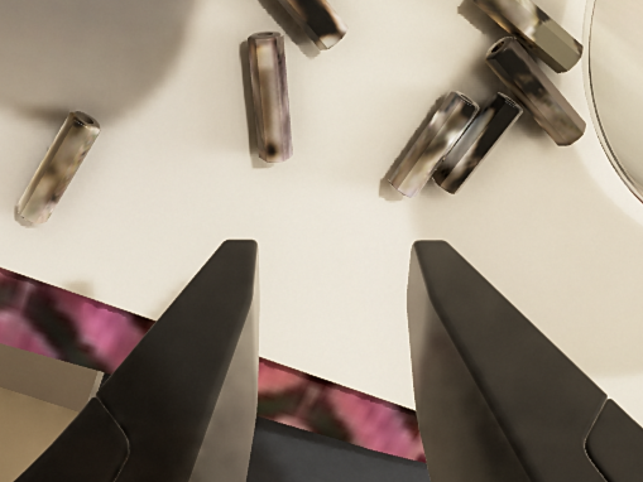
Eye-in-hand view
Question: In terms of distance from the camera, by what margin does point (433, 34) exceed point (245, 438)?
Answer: Around 2.4 inches

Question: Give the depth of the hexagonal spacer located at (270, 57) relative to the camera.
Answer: Around 6.0 inches

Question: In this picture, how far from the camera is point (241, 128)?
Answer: Around 6.5 inches

